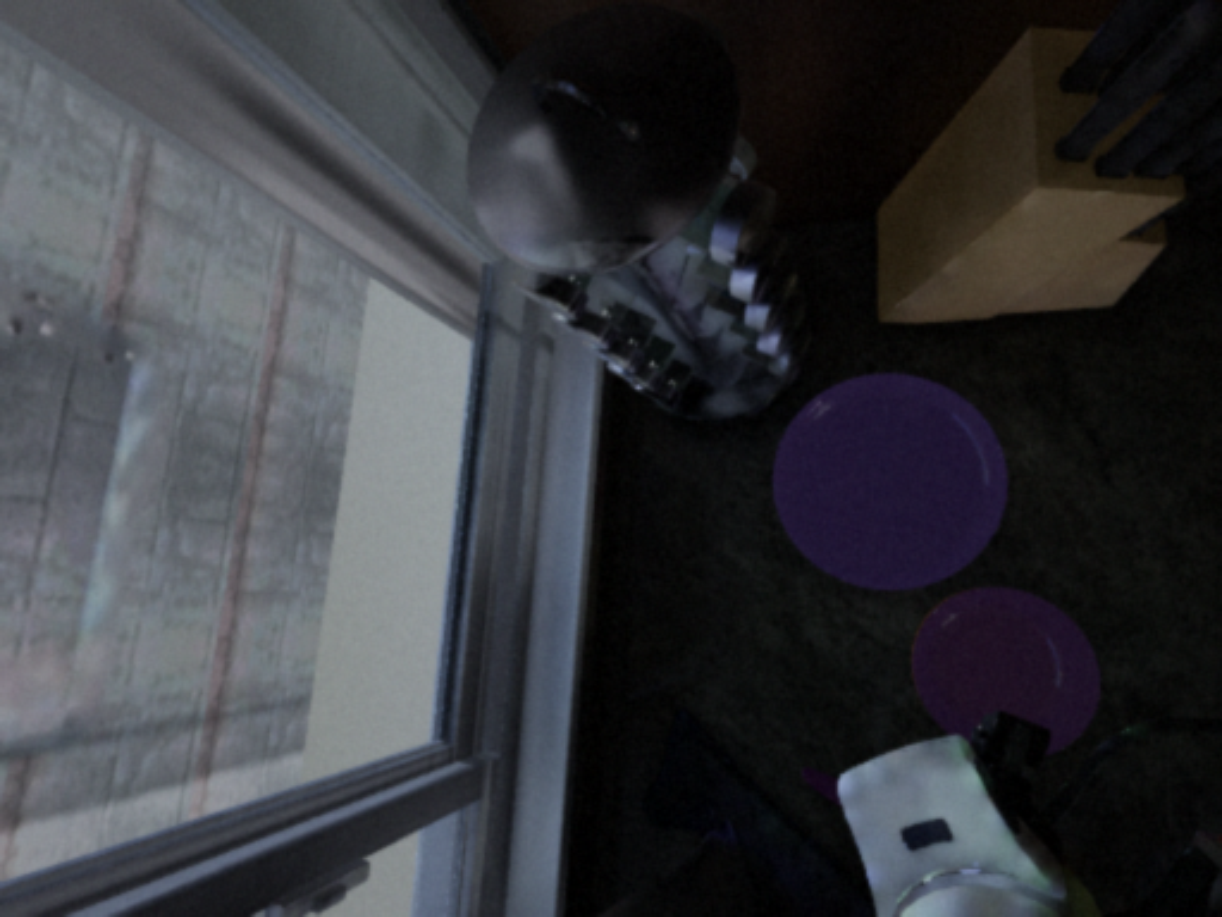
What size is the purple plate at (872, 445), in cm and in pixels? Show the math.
Real size ≈ 18.7 cm
Edge pixels: (890, 372), (890, 589)
Size in pixels = 589 - 372 = 217 px
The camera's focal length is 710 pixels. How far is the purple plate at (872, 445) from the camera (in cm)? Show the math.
Distance = focal length × real size / size in pixels = 710 × 18.7 / 217 = 61.2 cm
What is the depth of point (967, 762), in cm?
31.2
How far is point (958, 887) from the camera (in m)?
0.293
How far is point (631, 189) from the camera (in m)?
0.374
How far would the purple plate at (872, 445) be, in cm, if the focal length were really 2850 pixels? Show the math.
Distance = focal length × real size / size in pixels = 2850 × 18.7 / 217 = 245.6 cm
